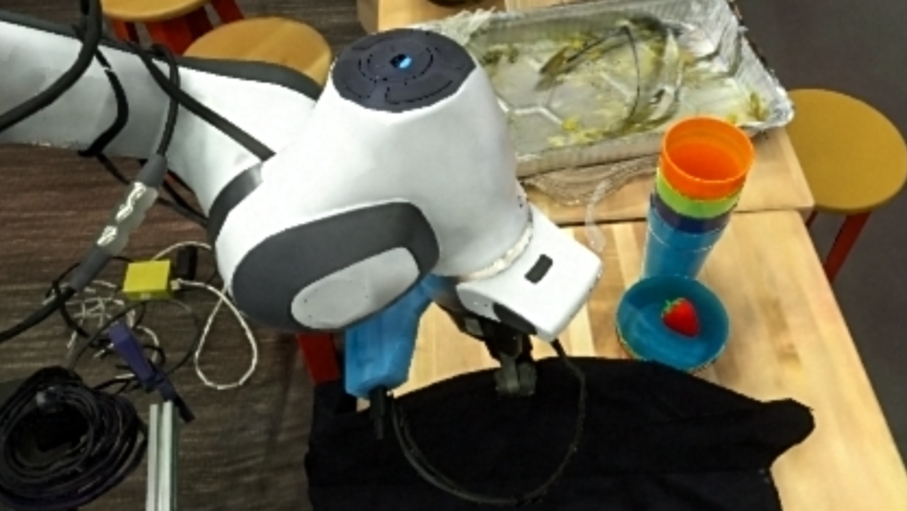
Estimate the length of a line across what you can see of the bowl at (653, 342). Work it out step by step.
Actual size ≈ 12.2 cm
Edges: (617, 321), (728, 321)
Size in pixels = 728 − 617 = 111 px
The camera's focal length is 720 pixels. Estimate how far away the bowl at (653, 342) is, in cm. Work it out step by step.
Distance = focal length × actual size ÷ size in pixels = 720 × 12.2 ÷ 111 = 79.1 cm
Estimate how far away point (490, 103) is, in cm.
37.5
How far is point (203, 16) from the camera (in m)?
1.99
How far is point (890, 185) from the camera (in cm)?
140.9
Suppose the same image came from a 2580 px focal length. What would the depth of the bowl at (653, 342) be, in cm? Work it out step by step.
Distance = focal length × actual size ÷ size in pixels = 2580 × 12.2 ÷ 111 = 283.6 cm
